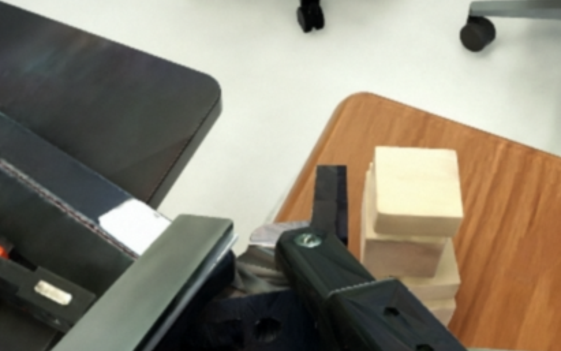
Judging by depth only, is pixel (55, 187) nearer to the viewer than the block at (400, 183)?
No
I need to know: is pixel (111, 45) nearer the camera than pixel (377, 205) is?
No
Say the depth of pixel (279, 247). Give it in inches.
4.7
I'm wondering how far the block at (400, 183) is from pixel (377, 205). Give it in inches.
0.5
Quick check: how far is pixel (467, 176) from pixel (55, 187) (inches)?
8.7
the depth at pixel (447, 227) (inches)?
9.4
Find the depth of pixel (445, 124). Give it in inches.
14.5
